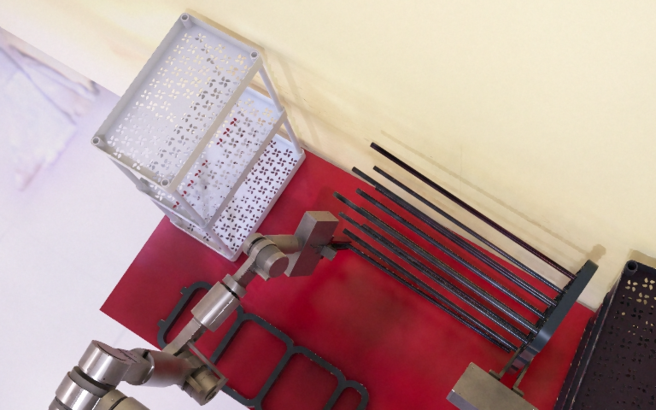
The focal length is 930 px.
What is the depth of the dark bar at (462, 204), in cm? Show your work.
Real size ≈ 48.7 cm
Opposite edges: (370, 143), (574, 278)
Size in pixels = √((574 - 370)² + (278 - 143)²) = 245 px
Distance = focal length · real size / size in pixels = 930 · 48.7 / 245 = 184.9 cm
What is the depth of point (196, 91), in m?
1.98
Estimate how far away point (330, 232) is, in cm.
227.0
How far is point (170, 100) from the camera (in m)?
1.98
